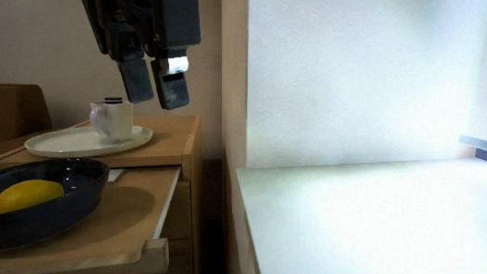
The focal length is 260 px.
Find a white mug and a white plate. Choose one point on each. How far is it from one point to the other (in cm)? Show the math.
White mug: pixel (103, 115), depth ≈ 62.1 cm
White plate: pixel (70, 141), depth ≈ 64.8 cm
Offset across the image ≈ 12.0 cm
Depth offset = 64.8 - 62.1 = 2.7 cm
Distance = sqrt(offset across the image^2 + depth offset^2) = sqrt(12.0^2 + 2.7^2) = 12.3 cm
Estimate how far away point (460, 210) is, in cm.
29.7
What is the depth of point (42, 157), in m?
0.547
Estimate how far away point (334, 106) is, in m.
0.415
